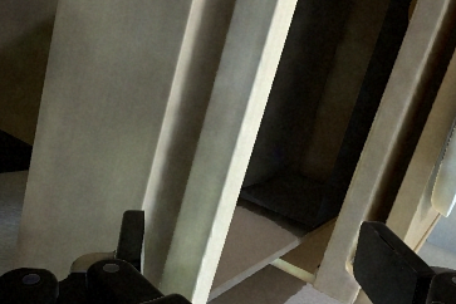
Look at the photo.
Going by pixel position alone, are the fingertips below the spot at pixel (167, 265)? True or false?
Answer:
false
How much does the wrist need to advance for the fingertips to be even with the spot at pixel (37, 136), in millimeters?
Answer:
132 mm
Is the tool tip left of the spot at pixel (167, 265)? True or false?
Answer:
false
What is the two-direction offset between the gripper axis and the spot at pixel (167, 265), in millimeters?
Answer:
left 29 mm, down 50 mm
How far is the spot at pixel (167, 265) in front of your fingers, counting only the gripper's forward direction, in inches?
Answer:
2.4 in
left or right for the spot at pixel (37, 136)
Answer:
left
